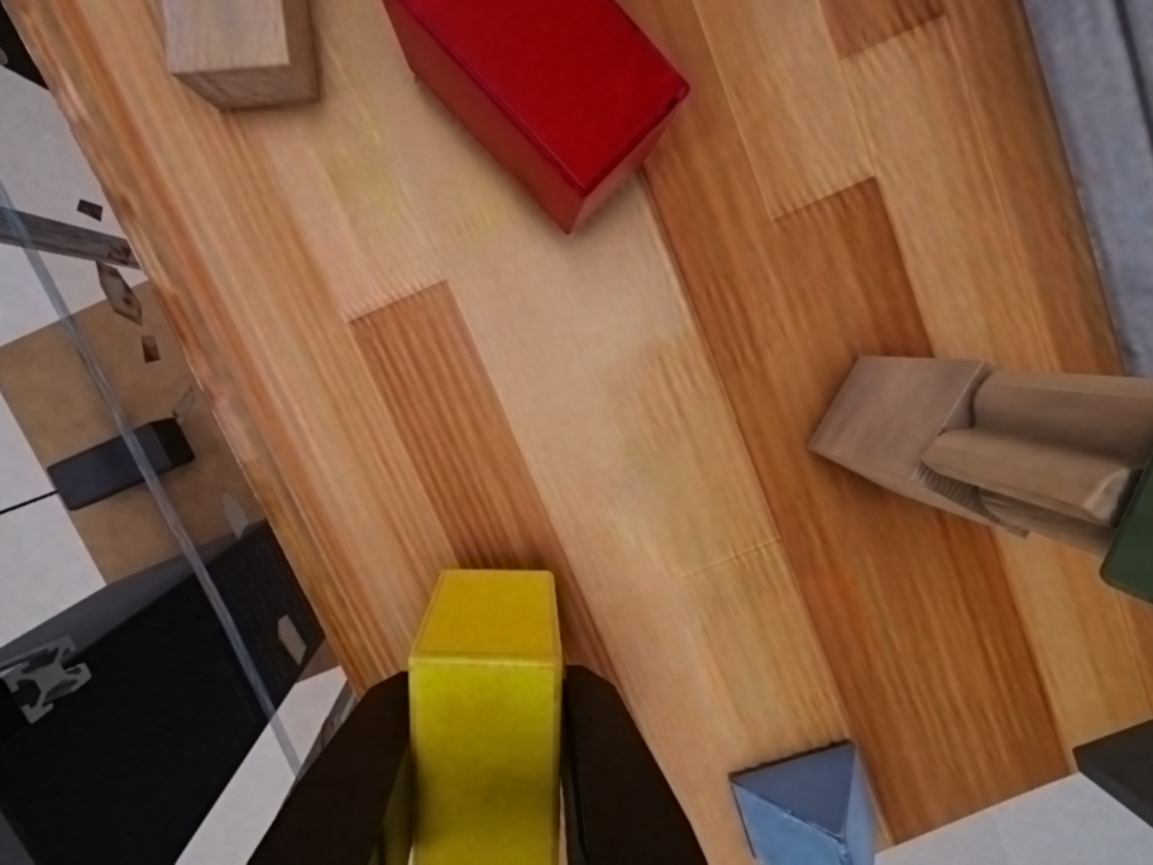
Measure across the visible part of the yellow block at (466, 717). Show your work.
Real size ≈ 2.7 cm
Edge pixels: (409, 717), (561, 717)
Size in the image = 561 - 409 = 152 px
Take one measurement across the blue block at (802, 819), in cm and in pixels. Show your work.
Real size ≈ 3.9 cm
Edge pixels: (745, 836), (870, 801)
Size in the image = √((870 - 745)² + (836 - 801)²) = 130 px
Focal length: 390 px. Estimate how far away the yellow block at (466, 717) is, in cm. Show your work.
Depth = focal length × real size / size in the image = 390 × 2.7 / 152 = 6.9 cm
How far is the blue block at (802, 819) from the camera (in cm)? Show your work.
Depth = focal length × real size / size in the image = 390 × 3.9 / 130 = 11.7 cm
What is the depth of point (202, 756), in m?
0.308
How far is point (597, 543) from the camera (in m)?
0.117
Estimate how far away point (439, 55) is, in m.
0.080
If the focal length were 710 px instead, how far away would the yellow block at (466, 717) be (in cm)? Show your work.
Depth = focal length × real size / size in the image = 710 × 2.7 / 152 = 12.6 cm
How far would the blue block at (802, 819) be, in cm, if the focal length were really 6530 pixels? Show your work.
Depth = focal length × real size / size in the image = 6530 × 3.9 / 130 = 195.9 cm
